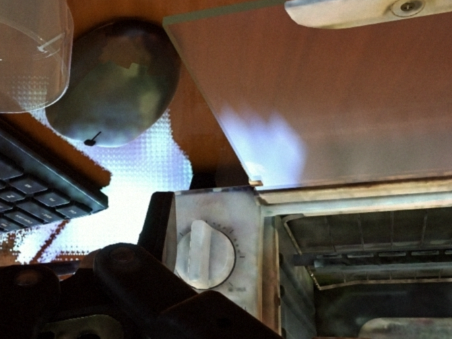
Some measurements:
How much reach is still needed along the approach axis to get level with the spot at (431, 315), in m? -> about 0.248 meters
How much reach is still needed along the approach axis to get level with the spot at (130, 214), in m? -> about 0.241 meters
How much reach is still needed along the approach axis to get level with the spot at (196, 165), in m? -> about 0.176 meters
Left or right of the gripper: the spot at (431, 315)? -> right
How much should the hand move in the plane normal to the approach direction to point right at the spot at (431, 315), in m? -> right by 0.156 meters / down by 0.223 meters
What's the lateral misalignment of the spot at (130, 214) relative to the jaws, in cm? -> left by 10.1 centimeters
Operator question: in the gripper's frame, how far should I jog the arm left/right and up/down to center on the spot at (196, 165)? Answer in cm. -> left by 4.5 centimeters / down by 5.7 centimeters
